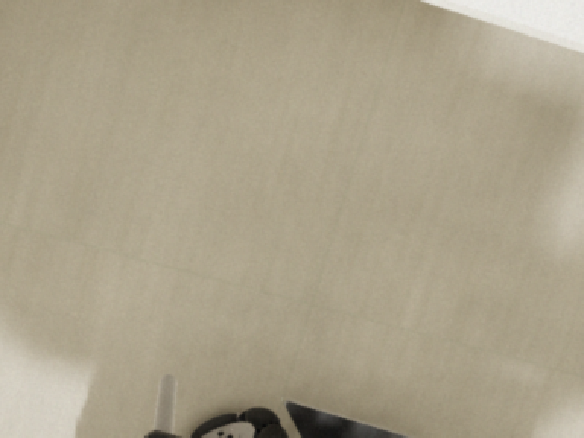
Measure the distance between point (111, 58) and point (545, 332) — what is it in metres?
0.668

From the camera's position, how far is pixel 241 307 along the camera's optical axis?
1.057 m

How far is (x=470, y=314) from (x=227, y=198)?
358mm

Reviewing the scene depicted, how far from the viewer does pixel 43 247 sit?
101.5 cm

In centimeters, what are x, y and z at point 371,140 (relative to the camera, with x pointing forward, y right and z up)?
(104.0, 10.1, 9.9)

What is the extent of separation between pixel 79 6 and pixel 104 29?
0.038 metres

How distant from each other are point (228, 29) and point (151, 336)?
0.399 m

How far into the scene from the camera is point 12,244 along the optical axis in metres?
1.011

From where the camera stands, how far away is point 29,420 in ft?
3.445

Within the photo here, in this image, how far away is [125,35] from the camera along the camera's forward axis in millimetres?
985

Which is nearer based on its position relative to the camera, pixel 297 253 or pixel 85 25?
pixel 85 25

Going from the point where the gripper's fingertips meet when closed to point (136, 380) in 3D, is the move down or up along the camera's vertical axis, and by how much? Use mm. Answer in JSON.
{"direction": "down", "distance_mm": 200}

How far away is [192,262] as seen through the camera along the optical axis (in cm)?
104.0

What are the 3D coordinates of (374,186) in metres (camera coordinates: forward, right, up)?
(1.050, 0.106, 0.042)

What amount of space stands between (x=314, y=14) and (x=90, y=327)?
482 millimetres

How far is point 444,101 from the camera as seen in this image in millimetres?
1042

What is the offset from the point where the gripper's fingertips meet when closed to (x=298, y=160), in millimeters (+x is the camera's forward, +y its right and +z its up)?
(918, 7, 83)

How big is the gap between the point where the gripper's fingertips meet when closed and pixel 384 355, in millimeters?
996

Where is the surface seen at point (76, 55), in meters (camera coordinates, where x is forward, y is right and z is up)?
(0.982, -0.259, 0.197)

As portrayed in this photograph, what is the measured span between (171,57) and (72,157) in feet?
0.566

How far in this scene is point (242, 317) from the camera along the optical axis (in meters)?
1.059

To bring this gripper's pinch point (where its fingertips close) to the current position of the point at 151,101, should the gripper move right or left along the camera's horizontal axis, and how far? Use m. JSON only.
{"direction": "left", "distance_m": 0.174}

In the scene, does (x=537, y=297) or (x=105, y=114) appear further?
(x=537, y=297)

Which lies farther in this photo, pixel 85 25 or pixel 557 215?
pixel 557 215

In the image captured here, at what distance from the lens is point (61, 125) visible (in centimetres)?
99.4
